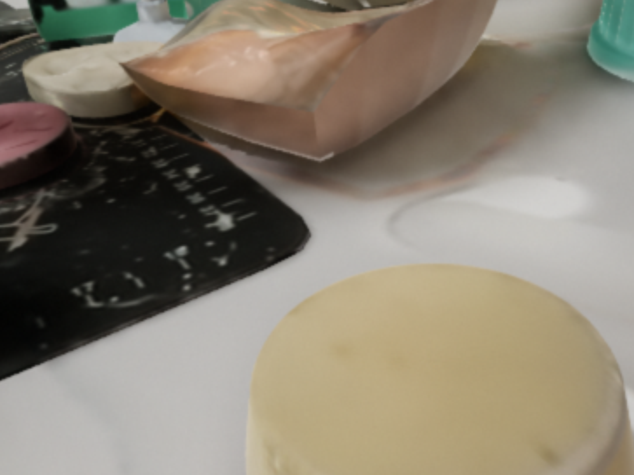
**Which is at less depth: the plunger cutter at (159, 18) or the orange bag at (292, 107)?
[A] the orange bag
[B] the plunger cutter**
[A]

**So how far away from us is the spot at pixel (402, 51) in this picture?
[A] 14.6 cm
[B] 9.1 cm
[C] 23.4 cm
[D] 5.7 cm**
[C]

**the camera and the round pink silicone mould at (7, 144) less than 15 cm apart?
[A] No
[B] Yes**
[A]

